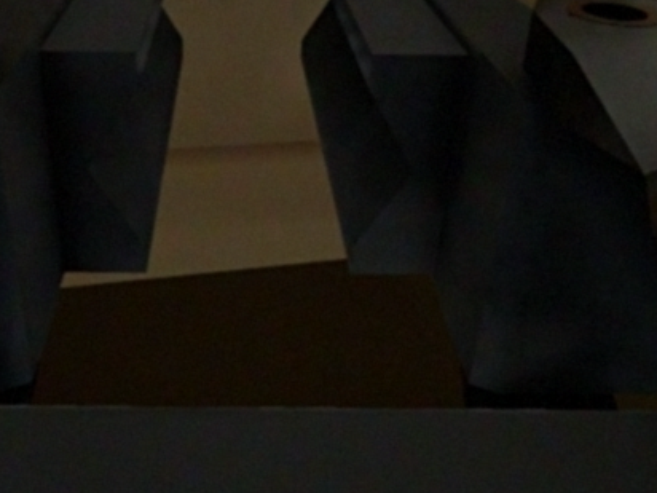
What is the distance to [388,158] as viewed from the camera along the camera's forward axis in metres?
0.069

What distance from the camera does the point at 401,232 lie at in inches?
2.65

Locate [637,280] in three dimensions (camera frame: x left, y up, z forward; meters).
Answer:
(-0.021, -0.002, 0.056)

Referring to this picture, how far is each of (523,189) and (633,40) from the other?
0.011m

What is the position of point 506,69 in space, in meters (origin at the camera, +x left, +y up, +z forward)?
(-0.012, 0.013, 0.053)

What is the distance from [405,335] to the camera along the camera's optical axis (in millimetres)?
114

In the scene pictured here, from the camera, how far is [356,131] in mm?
78

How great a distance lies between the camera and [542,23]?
1.86 inches

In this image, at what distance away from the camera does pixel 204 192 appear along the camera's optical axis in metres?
0.184

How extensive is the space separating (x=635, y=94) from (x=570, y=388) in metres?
0.028

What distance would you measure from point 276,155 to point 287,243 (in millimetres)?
97

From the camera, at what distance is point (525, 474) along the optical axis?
2.5 centimetres

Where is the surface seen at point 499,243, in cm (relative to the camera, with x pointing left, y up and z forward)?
(-1.2, 0.1, 5.4)

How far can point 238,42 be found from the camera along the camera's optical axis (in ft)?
0.805

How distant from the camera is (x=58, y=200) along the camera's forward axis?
61 millimetres
